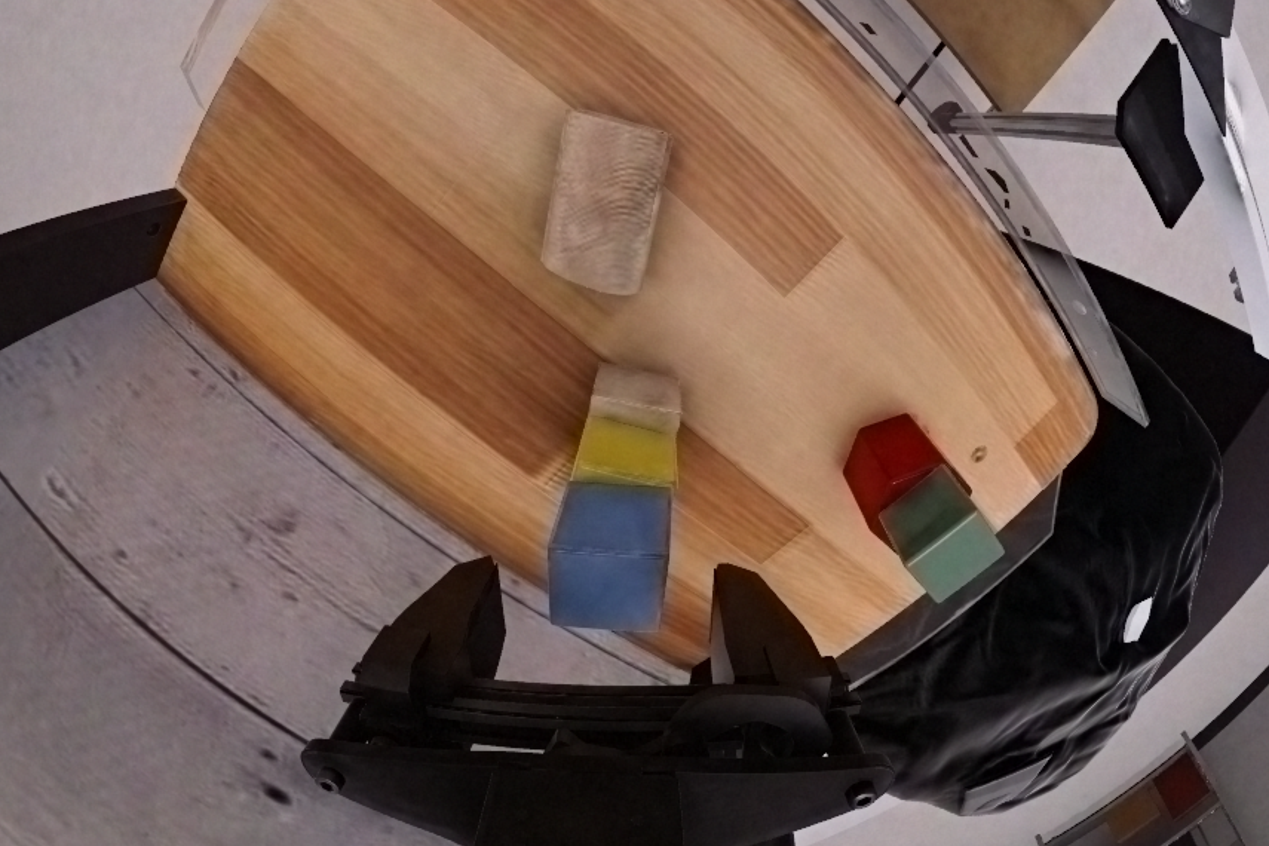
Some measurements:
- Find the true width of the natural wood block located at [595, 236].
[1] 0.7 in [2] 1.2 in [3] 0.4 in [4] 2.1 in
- [2] 1.2 in
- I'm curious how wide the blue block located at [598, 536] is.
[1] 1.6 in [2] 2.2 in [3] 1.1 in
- [3] 1.1 in
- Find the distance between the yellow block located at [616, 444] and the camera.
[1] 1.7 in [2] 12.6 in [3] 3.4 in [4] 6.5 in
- [4] 6.5 in
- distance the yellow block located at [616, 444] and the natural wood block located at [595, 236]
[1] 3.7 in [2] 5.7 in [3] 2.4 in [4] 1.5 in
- [3] 2.4 in
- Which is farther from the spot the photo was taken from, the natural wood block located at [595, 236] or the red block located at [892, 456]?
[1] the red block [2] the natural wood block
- [1] the red block
